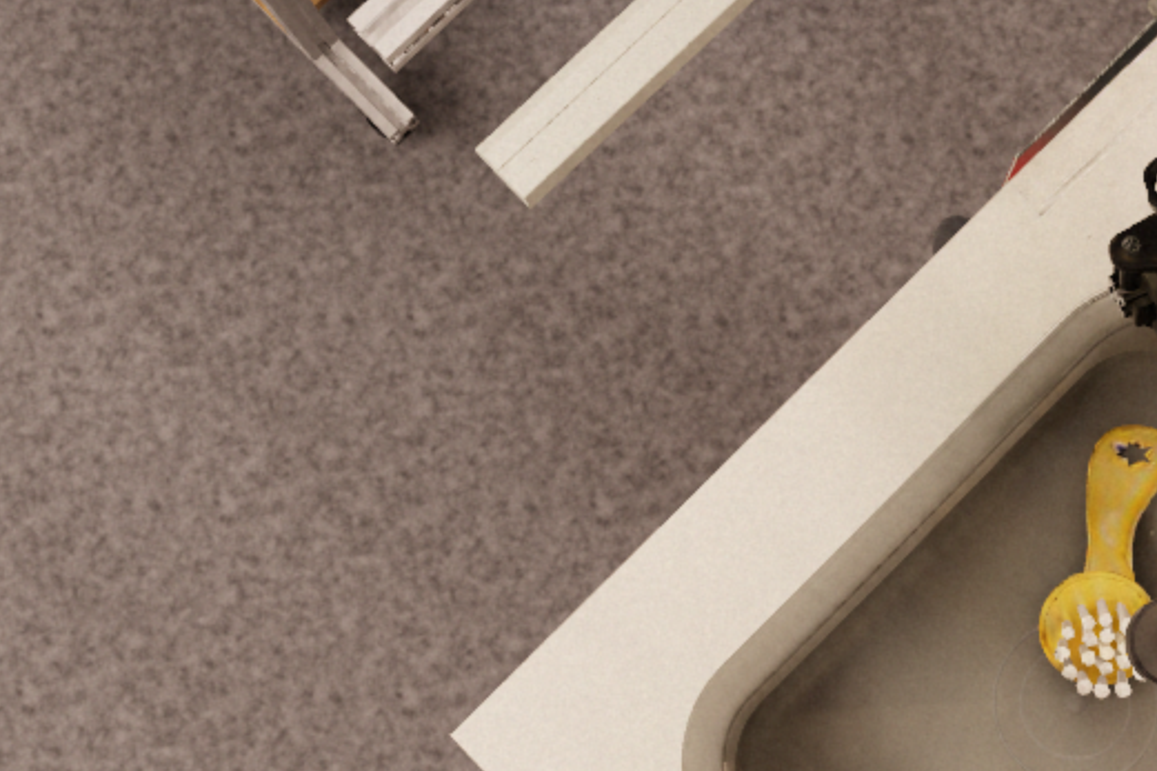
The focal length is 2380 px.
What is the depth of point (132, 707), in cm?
140.8
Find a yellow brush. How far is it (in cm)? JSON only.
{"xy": [1107, 603], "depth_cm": 82.2}
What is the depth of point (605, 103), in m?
0.800
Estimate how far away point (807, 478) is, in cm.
78.3
